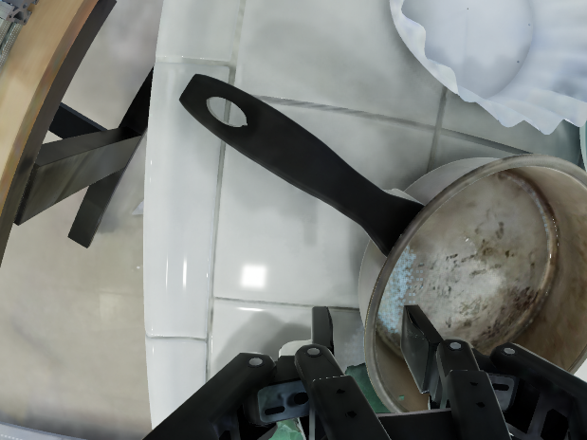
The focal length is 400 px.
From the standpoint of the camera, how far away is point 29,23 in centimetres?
30.9

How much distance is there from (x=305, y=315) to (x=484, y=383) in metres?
0.147

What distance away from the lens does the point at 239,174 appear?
20.5 cm

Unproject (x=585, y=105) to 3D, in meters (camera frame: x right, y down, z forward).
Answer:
(0.128, -0.055, 0.140)

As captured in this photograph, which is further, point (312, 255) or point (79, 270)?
point (79, 270)

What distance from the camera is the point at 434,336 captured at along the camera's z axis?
0.436 feet

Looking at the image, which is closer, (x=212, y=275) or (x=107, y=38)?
(x=212, y=275)

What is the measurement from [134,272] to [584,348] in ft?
3.890

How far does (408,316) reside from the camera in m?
0.151

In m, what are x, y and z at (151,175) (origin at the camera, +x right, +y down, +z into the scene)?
(-0.073, -0.024, 0.198)

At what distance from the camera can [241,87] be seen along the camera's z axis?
193 mm

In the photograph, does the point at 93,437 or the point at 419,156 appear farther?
the point at 93,437

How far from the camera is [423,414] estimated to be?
0.300 ft

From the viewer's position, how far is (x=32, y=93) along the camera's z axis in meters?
0.329

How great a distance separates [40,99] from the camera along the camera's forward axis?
349mm

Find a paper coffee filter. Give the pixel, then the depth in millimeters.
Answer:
(545, 22), 181 millimeters

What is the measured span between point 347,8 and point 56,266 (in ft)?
4.131

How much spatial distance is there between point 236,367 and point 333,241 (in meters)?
0.118
